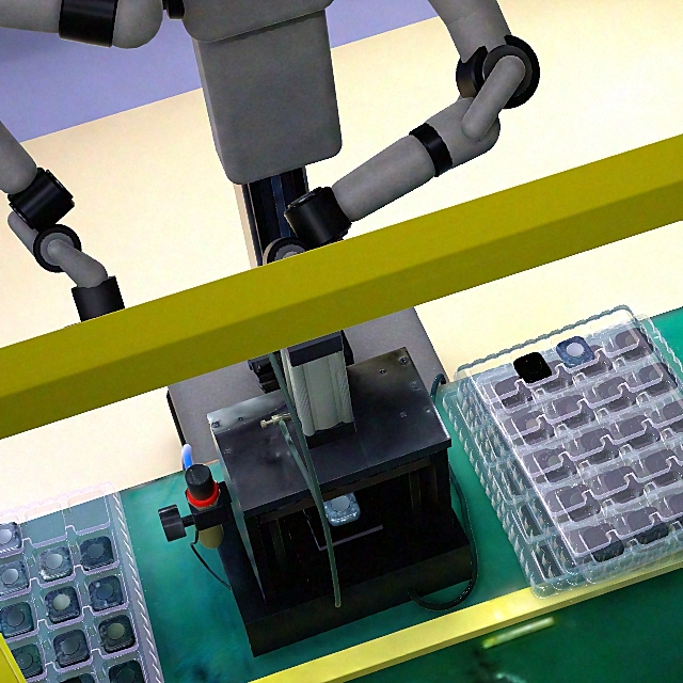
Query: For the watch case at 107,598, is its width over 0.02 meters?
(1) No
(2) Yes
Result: 2
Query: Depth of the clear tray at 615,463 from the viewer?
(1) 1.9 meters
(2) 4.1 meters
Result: 1
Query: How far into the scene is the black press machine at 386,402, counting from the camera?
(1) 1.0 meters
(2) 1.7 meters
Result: 2
